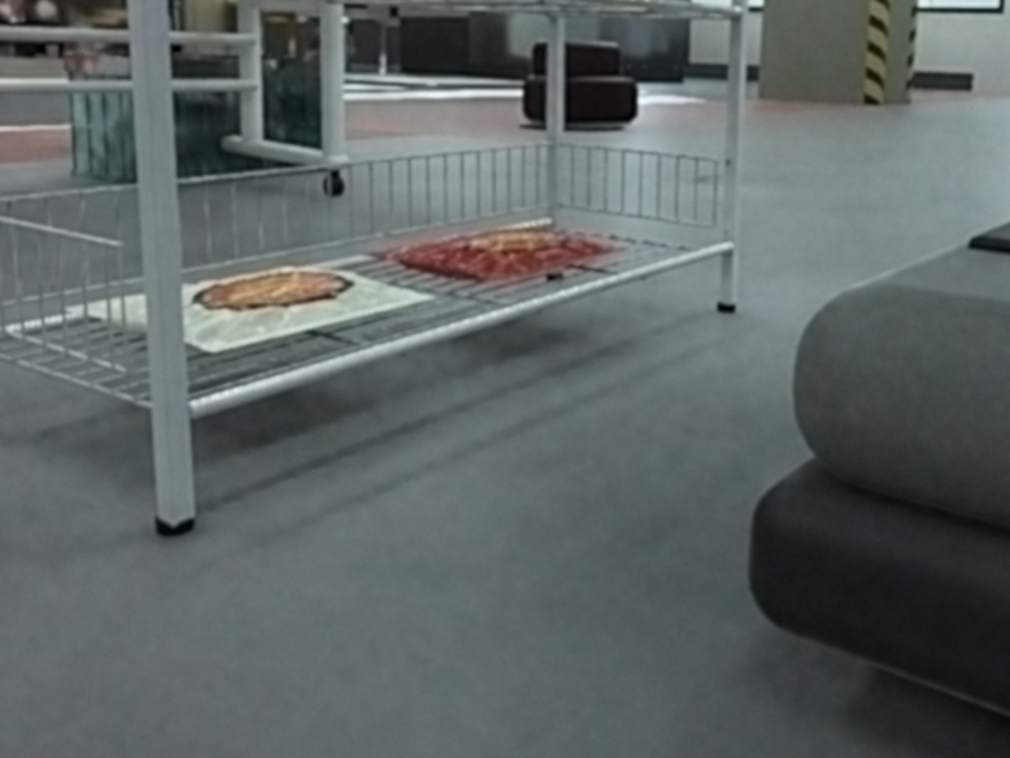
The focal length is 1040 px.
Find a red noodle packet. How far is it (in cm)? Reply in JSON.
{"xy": [469, 262], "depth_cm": 93.4}
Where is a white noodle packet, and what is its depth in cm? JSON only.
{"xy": [307, 291], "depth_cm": 77.9}
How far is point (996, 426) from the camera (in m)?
0.378
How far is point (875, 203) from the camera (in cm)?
212.9
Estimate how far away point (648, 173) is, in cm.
253.4
